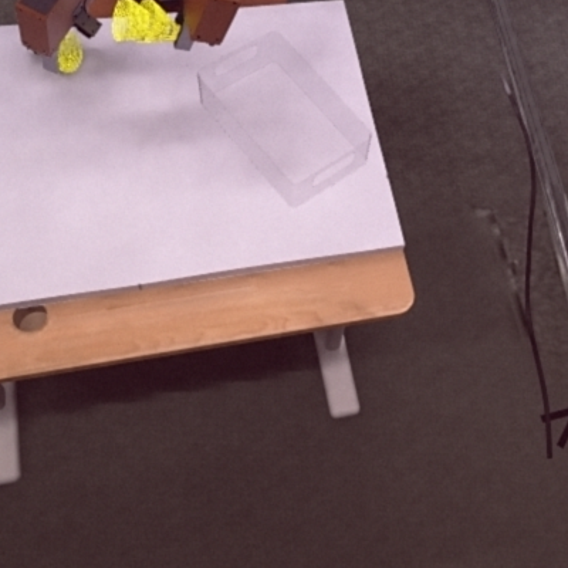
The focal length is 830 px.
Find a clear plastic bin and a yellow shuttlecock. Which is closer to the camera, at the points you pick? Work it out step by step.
Clear plastic bin: at (260, 105), depth ≈ 135.5 cm
Yellow shuttlecock: at (145, 17), depth ≈ 117.8 cm
Comparison: 117.8 < 135.5
Closer: yellow shuttlecock
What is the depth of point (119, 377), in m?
1.751
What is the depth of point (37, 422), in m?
1.688
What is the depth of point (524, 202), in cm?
208.2
